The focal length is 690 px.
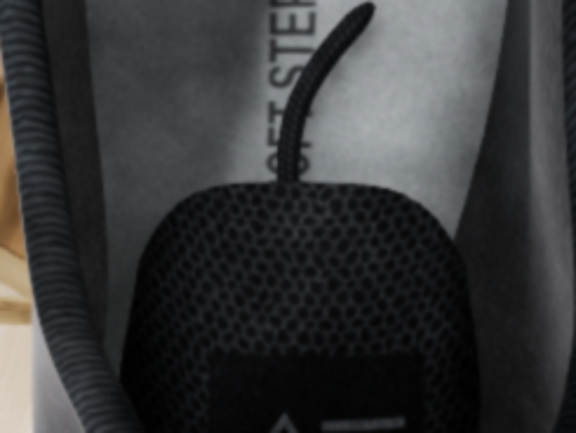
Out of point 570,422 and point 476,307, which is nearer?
point 570,422

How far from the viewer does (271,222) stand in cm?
9.1

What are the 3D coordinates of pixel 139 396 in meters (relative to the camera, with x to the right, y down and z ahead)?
(-0.020, 0.025, 0.093)

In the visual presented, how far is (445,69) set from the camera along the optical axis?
118 millimetres

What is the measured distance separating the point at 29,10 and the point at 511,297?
0.227 feet

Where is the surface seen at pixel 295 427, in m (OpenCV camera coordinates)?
(0.001, 0.027, 0.086)

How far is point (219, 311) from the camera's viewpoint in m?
0.09

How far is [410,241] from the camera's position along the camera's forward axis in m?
0.09

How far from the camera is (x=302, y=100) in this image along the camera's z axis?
0.12 meters

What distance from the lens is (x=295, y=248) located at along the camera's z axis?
0.09 meters

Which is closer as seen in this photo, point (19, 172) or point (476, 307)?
point (19, 172)

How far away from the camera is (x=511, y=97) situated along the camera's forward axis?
102 mm

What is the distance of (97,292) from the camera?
123mm

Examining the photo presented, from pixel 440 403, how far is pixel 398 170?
0.04 m

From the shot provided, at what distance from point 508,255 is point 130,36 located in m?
0.07

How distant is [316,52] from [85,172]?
0.04 metres

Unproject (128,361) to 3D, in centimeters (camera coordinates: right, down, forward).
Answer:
(-2.3, 2.1, 9.6)

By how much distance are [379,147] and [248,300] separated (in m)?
0.04

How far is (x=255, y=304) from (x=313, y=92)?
4.3 centimetres

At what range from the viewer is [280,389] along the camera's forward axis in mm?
86
